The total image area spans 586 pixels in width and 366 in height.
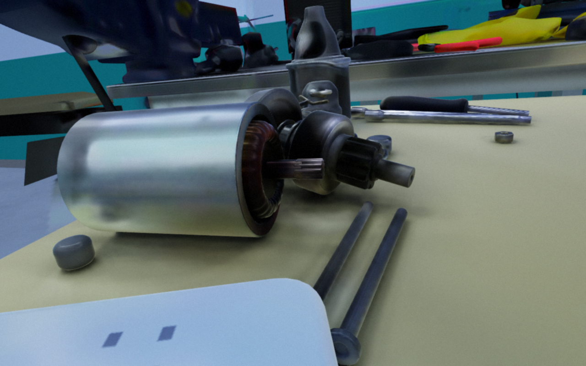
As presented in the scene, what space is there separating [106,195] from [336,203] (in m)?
0.118

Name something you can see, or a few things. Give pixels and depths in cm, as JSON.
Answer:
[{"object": "long through bolts", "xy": [352, 350], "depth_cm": 9.7}, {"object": "small dark grey cylinder", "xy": [77, 256], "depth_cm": 16.1}, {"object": "long through bolt", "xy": [326, 285], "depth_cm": 12.4}, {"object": "silver extension rods", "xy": [473, 118], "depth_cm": 34.8}, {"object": "silver motor component", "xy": [119, 190], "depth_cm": 15.7}]

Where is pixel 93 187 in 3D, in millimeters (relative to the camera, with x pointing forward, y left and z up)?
(161, 89, -2)

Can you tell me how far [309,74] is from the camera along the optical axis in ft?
1.265

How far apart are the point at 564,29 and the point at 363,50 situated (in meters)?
0.370

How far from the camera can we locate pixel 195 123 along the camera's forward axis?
0.153 metres

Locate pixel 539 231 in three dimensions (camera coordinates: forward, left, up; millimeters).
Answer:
(156, -107, -21)

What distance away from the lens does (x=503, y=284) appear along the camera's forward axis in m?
0.126

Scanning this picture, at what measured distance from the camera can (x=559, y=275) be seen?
5.02 inches

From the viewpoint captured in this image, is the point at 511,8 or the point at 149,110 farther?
the point at 511,8

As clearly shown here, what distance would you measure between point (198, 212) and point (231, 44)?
3.099ft

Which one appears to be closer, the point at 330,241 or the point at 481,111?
the point at 330,241

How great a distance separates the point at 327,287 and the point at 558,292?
0.252ft

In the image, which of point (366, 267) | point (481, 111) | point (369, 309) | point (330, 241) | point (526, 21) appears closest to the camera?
point (369, 309)

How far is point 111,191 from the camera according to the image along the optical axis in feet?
0.520

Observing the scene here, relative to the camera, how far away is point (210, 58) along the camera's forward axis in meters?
0.751

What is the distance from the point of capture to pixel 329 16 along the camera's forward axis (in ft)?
3.854

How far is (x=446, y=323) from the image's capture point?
11.2cm
